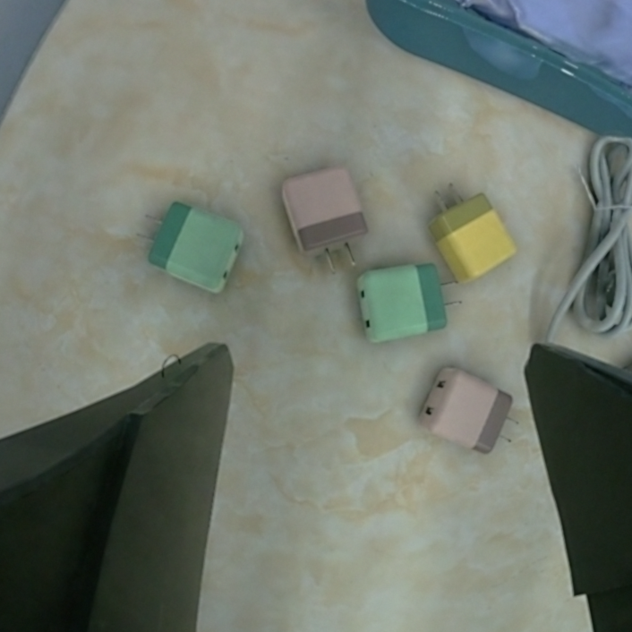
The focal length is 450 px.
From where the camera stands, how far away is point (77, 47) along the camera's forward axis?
0.28m

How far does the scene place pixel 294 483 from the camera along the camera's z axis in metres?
0.27

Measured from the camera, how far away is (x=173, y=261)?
24.4 cm

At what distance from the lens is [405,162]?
0.954 ft

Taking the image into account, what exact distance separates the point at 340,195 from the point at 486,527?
0.803 ft

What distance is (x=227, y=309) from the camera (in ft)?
0.89

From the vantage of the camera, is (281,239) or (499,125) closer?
(281,239)

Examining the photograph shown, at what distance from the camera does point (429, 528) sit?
0.27 metres

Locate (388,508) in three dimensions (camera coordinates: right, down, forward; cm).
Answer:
(4.6, 12.6, 27.0)

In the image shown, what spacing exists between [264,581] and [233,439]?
3.97 inches

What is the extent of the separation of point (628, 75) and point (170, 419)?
41.0 cm

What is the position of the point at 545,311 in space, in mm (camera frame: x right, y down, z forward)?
(164, 0, 291)

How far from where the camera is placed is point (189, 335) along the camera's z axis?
26.8 centimetres

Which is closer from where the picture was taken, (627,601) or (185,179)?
(627,601)

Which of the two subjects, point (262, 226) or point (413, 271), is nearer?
point (413, 271)

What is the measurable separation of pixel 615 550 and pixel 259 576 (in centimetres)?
25.2

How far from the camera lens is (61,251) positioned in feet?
0.87
